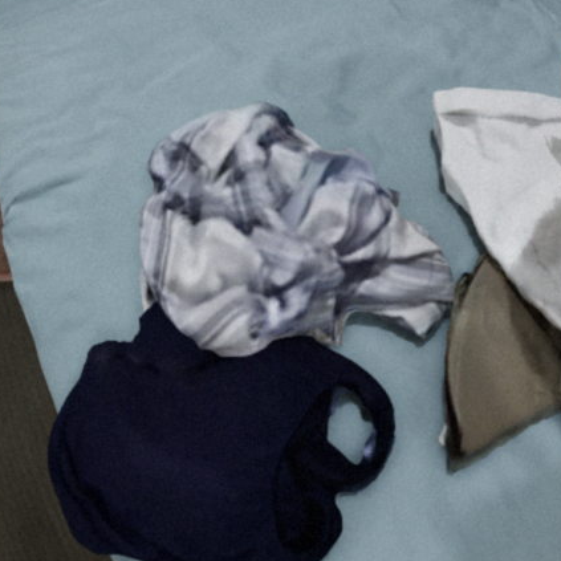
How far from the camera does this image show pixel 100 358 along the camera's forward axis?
0.34m

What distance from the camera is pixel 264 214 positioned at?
1.098 ft

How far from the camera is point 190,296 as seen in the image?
1.029 ft

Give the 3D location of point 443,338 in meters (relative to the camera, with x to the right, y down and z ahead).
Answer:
(0.150, 0.054, 0.384)

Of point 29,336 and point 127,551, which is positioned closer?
point 127,551

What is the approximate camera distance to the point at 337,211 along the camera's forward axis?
13.17 inches

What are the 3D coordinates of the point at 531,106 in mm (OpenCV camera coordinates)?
(288, -192, 419)

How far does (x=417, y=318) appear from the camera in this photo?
36.6 centimetres

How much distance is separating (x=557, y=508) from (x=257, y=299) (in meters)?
0.32

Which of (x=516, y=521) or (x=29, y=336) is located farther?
(x=29, y=336)

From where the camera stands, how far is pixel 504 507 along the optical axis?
303 millimetres

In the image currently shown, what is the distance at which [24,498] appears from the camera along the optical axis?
1020mm

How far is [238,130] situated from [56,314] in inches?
10.53

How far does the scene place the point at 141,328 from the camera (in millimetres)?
339

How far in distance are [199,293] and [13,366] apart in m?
1.22

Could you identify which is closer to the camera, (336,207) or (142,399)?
(142,399)

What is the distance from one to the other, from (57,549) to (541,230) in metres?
1.31
